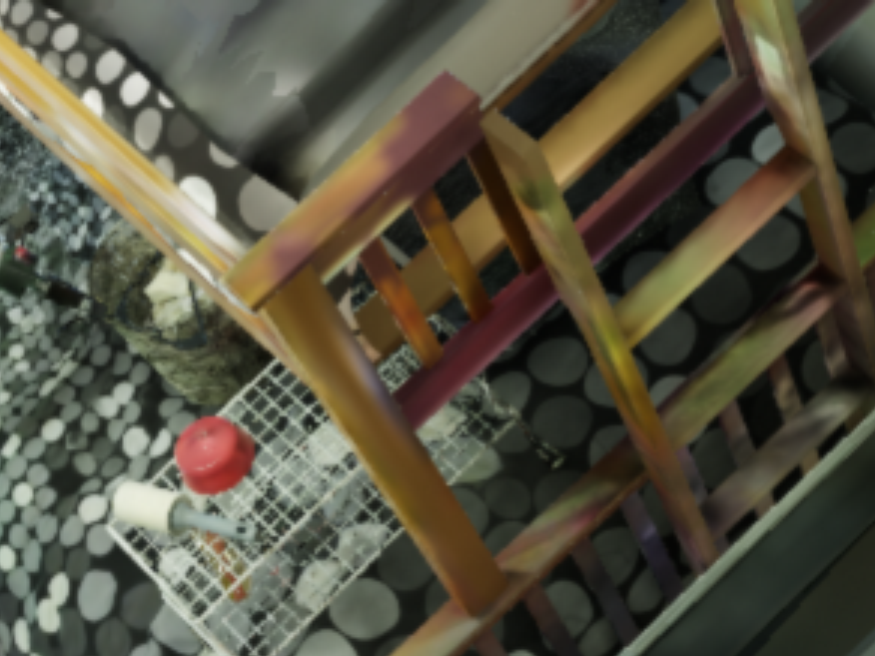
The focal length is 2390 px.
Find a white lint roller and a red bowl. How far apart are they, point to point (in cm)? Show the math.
White lint roller: at (181, 516), depth ≈ 341.2 cm
Red bowl: at (232, 453), depth ≈ 342.5 cm
Difference in the image plane ≈ 11.6 cm
Depth difference = 342.5 - 341.2 = 1.3 cm
Straight-line distance = sqrt(difference in the image plane^2 + depth difference^2) = sqrt(11.6^2 + 1.3^2) = 11.7 cm
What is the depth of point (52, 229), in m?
4.249
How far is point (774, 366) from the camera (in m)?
3.559
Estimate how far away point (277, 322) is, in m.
2.761
